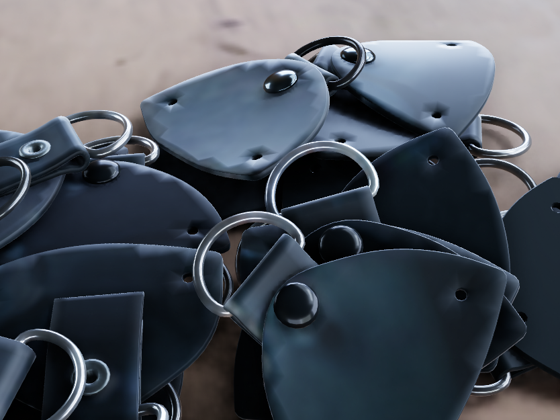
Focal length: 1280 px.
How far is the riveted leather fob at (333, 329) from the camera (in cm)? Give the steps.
Real span ≈ 5.0 cm
Edges: (200, 299), (483, 364)
Span in the image = √((483 - 200)² + (364 - 299)²) = 290 px
Distance from the camera = focal length · real span / span in the image = 1280 · 5.0 / 290 = 22.1 cm
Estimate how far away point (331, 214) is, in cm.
23.9
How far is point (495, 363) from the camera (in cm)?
22.9
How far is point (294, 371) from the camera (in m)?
0.22
